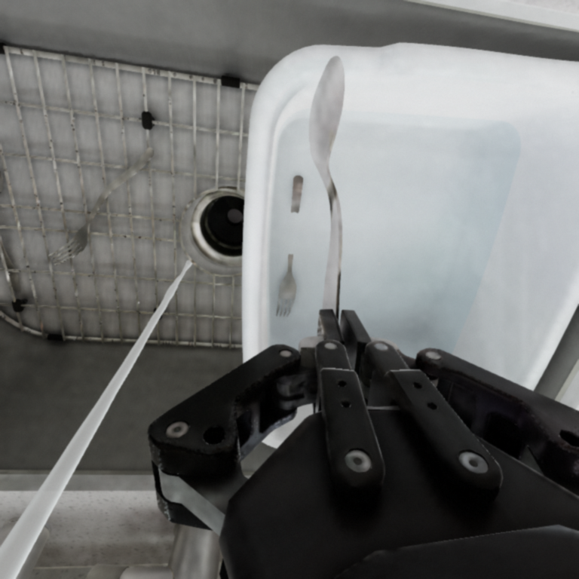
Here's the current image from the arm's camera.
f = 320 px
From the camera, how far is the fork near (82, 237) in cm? 40.2
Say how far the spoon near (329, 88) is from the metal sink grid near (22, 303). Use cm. 50.1
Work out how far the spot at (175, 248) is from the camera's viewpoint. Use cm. 42.9
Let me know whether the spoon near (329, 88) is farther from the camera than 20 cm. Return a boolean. false
